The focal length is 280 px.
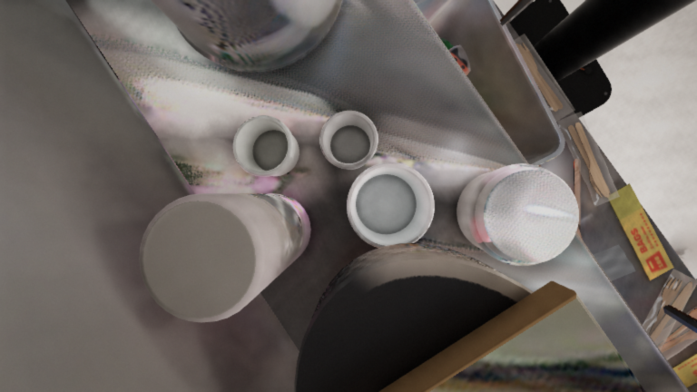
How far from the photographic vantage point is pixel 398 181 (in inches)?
10.55

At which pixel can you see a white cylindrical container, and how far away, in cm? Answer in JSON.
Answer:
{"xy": [533, 217], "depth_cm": 21.7}

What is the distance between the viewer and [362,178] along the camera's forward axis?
22.5 cm

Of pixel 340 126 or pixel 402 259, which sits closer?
pixel 402 259

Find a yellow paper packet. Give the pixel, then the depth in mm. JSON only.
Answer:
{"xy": [625, 213], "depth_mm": 561}

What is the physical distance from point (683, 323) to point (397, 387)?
1.406 ft

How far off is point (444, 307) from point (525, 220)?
113 millimetres

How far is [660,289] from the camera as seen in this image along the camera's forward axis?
560 millimetres

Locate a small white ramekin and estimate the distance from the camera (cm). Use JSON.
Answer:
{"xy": [350, 149], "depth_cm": 27.1}

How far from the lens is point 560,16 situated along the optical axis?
1.078 meters

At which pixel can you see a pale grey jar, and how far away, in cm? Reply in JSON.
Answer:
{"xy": [193, 259], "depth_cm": 15.0}

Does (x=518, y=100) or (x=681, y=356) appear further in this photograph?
(x=681, y=356)

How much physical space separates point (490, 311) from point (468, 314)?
1.2 centimetres

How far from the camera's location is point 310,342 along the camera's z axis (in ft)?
0.531

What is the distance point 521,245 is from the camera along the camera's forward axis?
21.7cm

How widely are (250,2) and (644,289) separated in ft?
2.738

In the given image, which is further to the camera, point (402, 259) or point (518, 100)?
point (518, 100)

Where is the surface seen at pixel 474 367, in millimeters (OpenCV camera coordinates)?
(62, 85, 137)

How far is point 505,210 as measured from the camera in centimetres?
21.8

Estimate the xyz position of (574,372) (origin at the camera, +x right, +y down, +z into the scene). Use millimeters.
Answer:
(110, 86, 134)

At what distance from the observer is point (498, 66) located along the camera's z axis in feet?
1.457
